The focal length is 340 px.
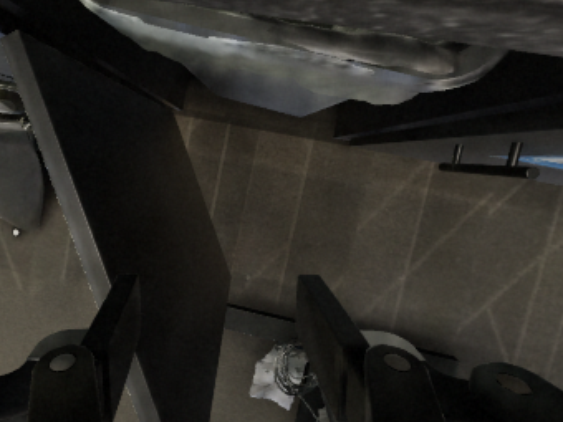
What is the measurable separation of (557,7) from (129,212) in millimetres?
357

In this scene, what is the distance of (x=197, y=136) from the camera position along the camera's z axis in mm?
909

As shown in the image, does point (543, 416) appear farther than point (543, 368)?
No

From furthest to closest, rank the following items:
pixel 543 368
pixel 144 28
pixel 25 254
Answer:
pixel 543 368 → pixel 25 254 → pixel 144 28

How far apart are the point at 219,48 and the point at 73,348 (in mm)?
308

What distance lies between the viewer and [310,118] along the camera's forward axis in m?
0.939

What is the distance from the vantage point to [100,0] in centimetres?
24.7

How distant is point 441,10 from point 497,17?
0.015m

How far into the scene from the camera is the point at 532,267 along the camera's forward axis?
106.3 cm

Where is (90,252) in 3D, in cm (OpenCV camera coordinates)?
(-17.0, 3.5, 26.6)

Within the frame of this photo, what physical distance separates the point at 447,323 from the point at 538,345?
0.219 m

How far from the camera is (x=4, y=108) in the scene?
61.8 cm

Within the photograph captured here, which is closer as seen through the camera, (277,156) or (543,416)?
(543,416)

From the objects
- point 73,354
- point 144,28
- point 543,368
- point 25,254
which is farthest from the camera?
point 543,368

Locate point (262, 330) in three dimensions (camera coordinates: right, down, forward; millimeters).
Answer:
(-81, 320, 987)

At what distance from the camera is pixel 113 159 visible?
1.146ft

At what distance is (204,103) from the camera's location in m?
0.897

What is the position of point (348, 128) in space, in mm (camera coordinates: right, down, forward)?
(130, -199, 821)

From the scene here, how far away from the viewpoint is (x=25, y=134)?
0.675m

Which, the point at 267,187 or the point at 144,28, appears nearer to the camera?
the point at 144,28

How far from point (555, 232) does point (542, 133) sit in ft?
2.758

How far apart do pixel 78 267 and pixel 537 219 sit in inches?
49.01

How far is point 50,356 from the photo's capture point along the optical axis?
63 millimetres
